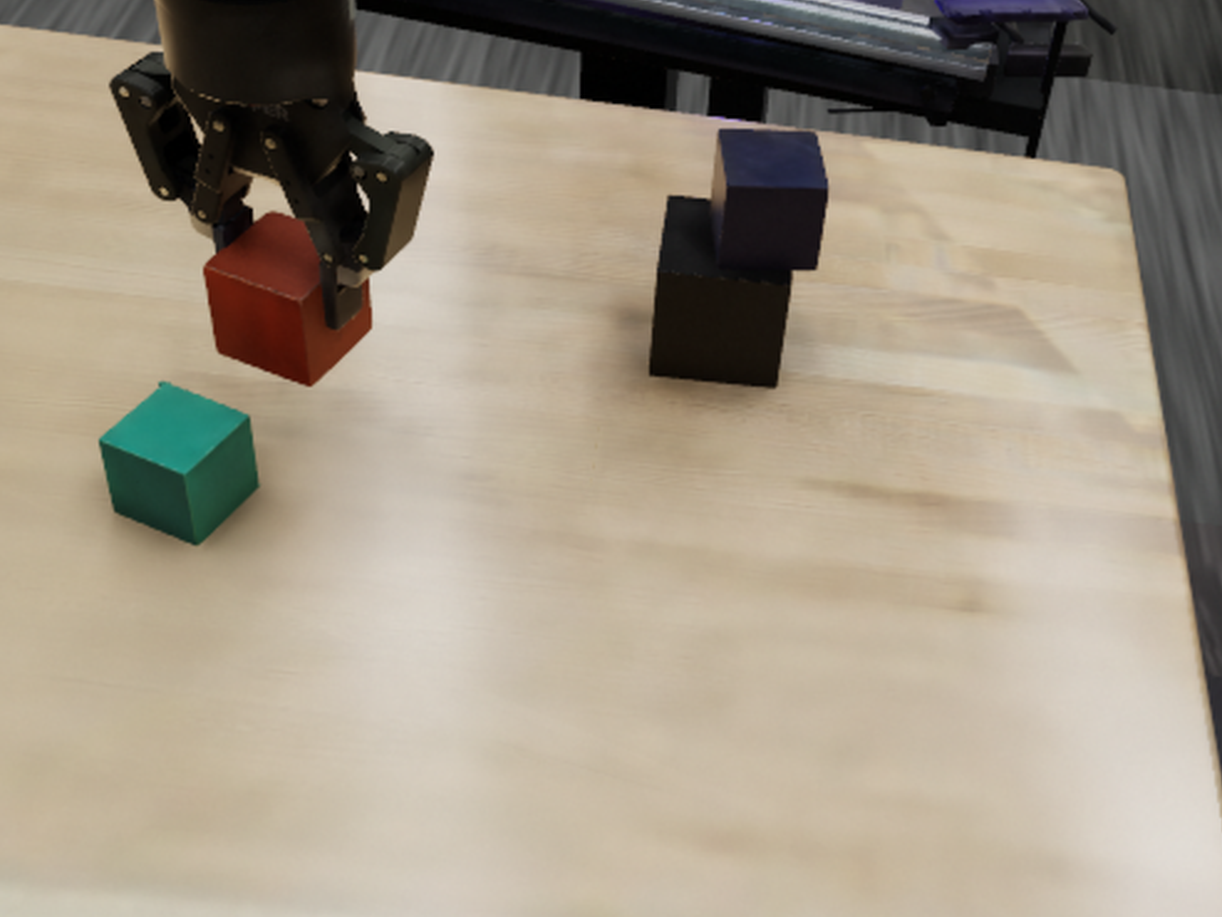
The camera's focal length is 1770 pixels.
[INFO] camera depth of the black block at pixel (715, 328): 88 cm
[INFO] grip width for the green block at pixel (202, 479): 7 cm
